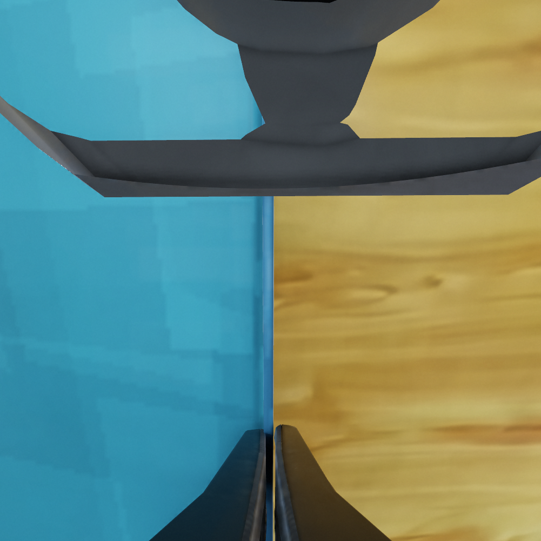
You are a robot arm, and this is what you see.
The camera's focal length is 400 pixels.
1. What depth would a depth sensor at the camera report for the point at [113, 363] (mm)?
120 millimetres.
2. Tell me the distance from the viewpoint to the point at [19, 305]. (Unit: mm)
126 millimetres.
3. How far away does the point at [393, 351] sit from the point where this was shot (mm)?
263 millimetres.
4. For this image, determine the depth of the point at [162, 360]. (Unit: mm)
114 millimetres.
5. Report the point-to-point distance between the point at [393, 351] and the point at [98, 421]. (Unit: mm)
191 millimetres.
6. The point at [114, 278] — depth (mm)?
111 millimetres.
7. camera-to-point at [351, 369] minus camera-to-point at [98, 421] (mm)?
136 millimetres.
